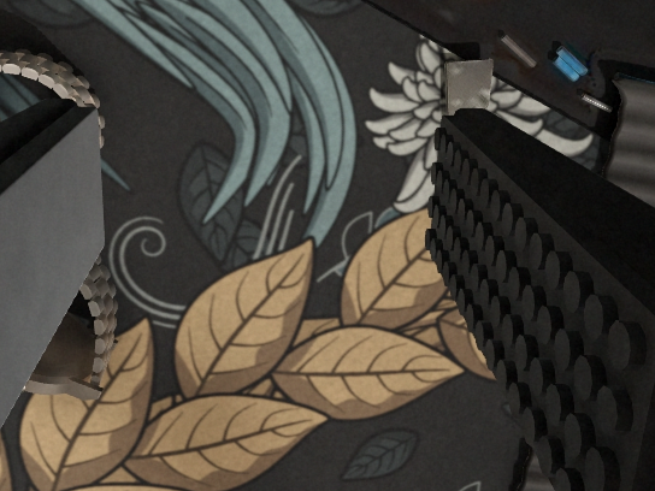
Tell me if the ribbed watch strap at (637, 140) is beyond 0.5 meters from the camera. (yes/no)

No

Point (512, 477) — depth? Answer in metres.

0.238

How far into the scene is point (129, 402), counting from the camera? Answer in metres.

0.212

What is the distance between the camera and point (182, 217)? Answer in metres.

0.200

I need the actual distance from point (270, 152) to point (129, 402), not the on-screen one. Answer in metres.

0.080

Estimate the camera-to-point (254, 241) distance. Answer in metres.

0.205

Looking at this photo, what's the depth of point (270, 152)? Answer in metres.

0.199

